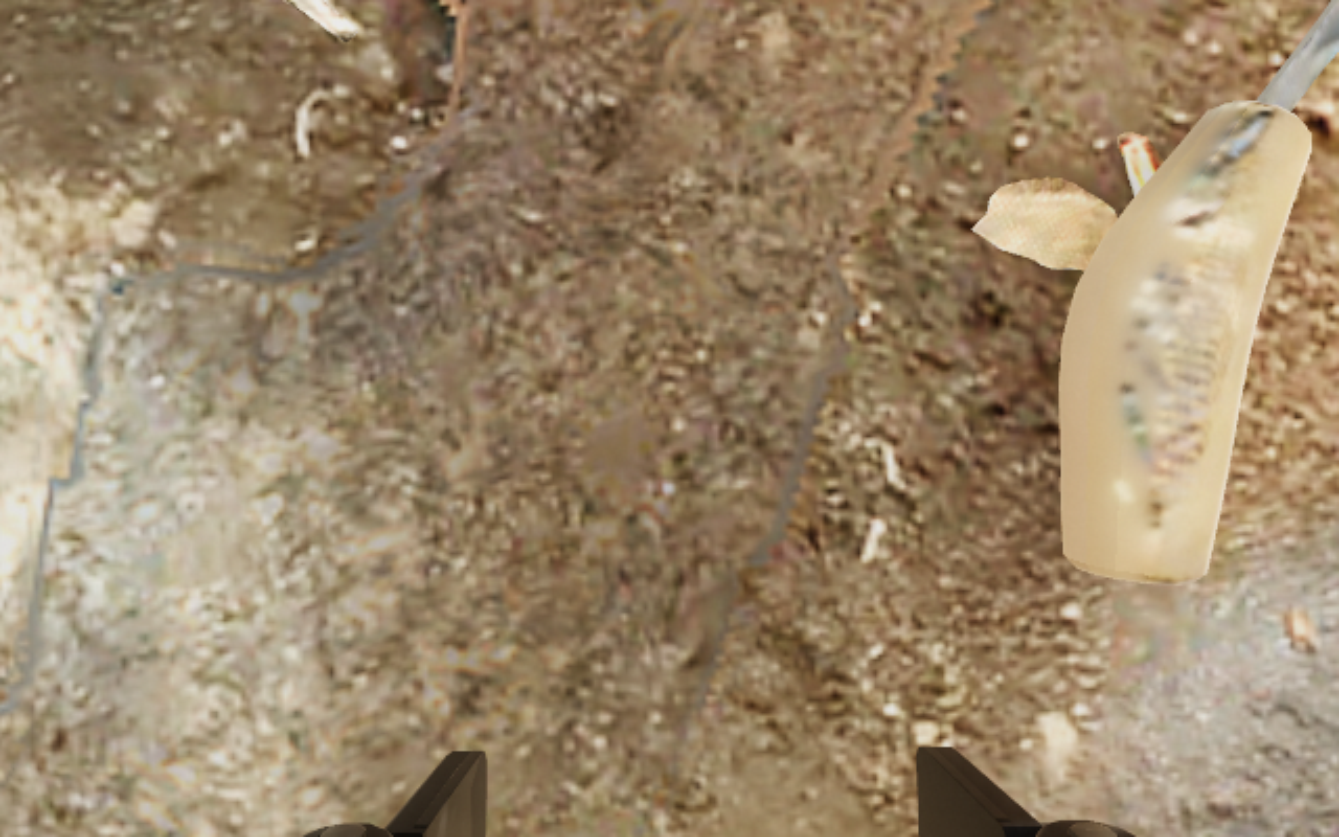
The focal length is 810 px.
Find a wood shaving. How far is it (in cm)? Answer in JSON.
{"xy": [1053, 233], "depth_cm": 25.1}
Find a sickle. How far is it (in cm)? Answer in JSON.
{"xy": [1233, 187], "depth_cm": 21.3}
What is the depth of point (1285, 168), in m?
0.215
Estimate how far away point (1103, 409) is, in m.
0.221
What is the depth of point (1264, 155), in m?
0.215
